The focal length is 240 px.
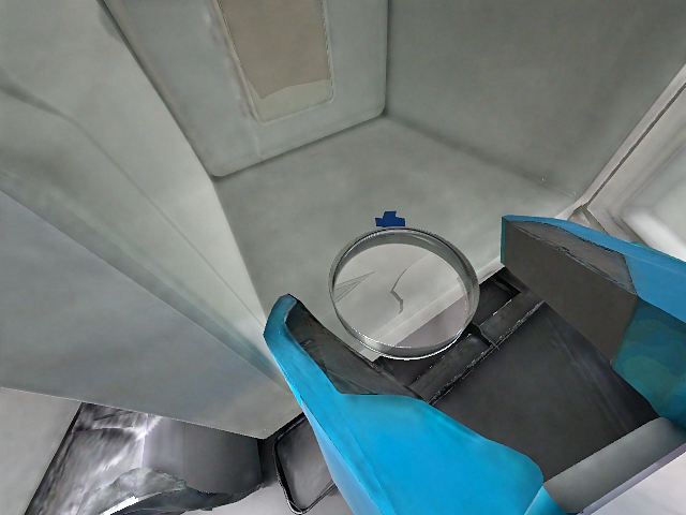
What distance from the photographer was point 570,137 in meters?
0.190

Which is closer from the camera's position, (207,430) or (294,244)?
(207,430)

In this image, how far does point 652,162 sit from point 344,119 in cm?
29.4

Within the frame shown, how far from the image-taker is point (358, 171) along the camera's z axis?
26.6 centimetres

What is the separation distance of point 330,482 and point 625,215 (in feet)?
0.886

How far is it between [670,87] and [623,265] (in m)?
0.176

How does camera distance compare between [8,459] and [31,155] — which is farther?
[8,459]

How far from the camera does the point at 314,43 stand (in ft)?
0.843

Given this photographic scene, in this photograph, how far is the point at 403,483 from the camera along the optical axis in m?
0.041

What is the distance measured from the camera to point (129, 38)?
0.188m

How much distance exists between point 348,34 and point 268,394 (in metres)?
0.355

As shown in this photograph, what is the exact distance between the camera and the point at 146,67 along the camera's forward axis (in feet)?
0.661

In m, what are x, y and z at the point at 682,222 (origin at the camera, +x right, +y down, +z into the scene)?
(0.206, -0.021, 0.145)

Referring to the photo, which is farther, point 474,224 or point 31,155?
point 474,224

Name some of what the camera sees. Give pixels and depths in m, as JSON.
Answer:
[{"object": "clear petri dish", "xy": [398, 304], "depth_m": 0.155}]

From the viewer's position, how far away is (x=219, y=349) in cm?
7.3

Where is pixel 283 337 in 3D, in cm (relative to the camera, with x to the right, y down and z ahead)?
(-2.1, 2.8, 8.3)

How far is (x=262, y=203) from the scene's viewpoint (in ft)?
0.808
